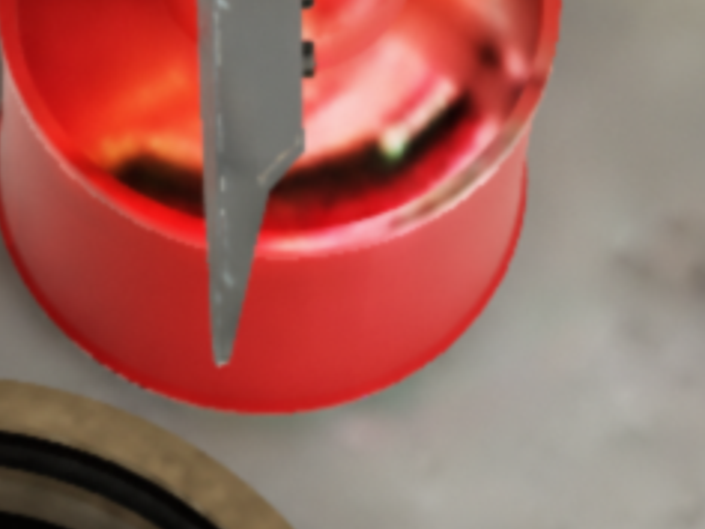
depth to pixel <129, 482> = 89.0 centimeters
range to pixel <494, 288> = 98.1 centimeters
pixel <73, 252> distance from viewpoint = 95.2 centimeters
pixel <129, 482> ↔ pixel <494, 288> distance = 11.0 centimeters
